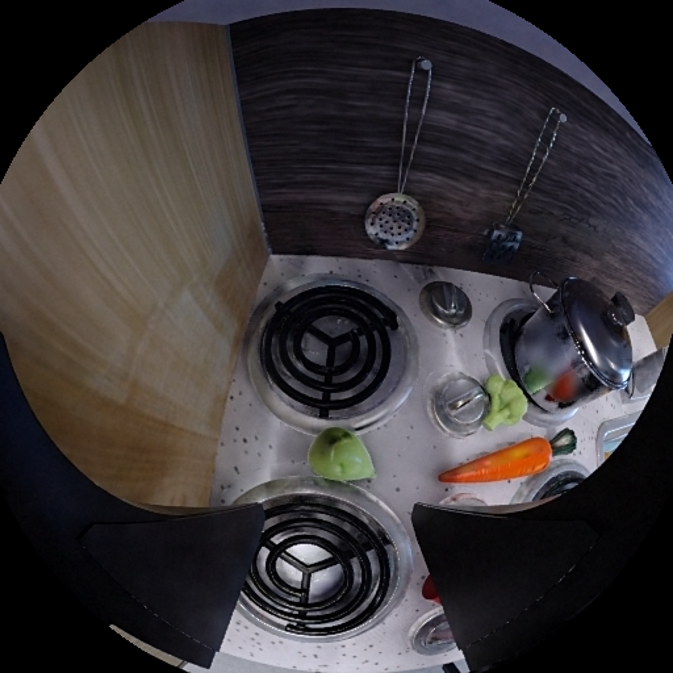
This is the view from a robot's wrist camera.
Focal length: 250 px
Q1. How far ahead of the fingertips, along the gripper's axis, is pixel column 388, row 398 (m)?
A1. 0.081

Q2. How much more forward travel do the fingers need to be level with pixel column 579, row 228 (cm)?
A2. 9.9

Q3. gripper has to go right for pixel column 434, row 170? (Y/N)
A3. Y.

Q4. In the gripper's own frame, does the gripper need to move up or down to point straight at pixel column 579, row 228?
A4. up

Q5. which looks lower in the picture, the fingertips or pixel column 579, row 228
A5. The fingertips.

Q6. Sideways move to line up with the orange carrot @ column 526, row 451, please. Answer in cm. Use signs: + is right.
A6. 13.3

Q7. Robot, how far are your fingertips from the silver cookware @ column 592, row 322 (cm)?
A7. 18.2

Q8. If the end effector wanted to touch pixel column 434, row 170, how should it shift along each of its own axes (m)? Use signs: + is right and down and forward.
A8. 0.075, -0.192, 0.101

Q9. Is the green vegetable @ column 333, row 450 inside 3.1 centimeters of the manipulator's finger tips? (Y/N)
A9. N.

